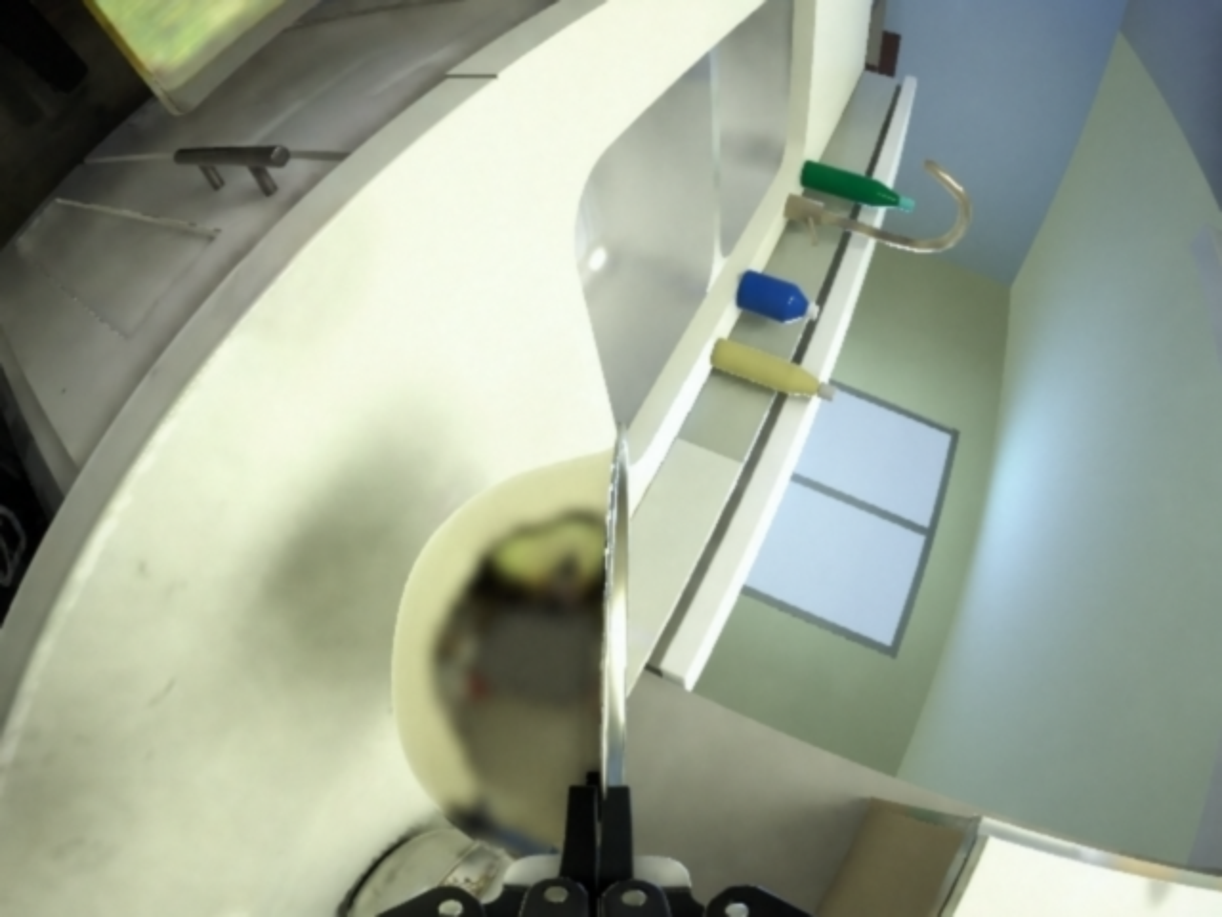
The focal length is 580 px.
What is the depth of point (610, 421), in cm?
59.9
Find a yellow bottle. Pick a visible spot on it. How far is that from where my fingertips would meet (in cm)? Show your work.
Where the fingertips would meet: pixel (600, 814), depth ≈ 13.1 cm
Yellow bottle: pixel (770, 365), depth ≈ 83.7 cm
Ahead = object depth − fingertip depth = 83.7 − 13.1 = 70.6 cm
Right of the fingertips ≈ 24.1 cm
Down from the fingertips ≈ -23.1 cm
Total distance = √(ahead² + right² + down²) = √(70.6² + 24.1² + (-23.1)²) = 78.1 cm
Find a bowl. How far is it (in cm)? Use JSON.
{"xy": [554, 715], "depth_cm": 13.8}
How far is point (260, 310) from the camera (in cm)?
19.9
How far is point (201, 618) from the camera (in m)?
0.216
